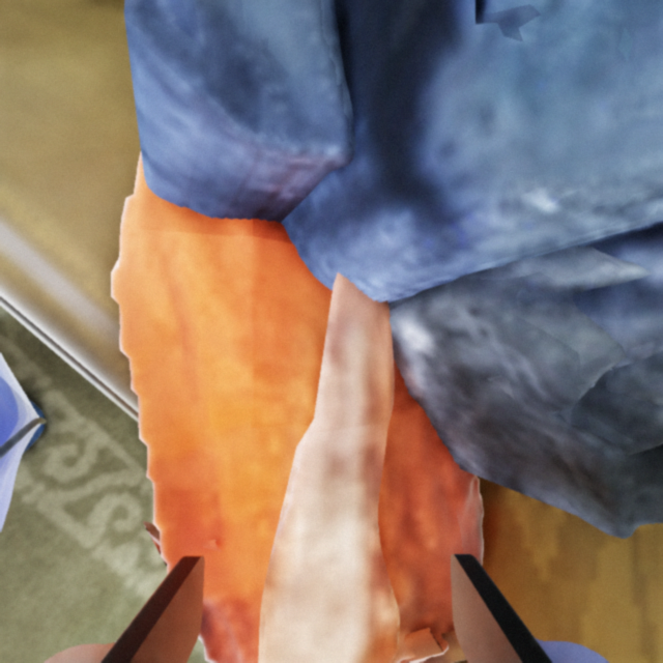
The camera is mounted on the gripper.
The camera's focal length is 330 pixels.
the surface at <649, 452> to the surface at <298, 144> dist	15.6 cm
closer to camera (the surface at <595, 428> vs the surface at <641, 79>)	The surface at <641, 79>
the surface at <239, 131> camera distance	9.8 cm
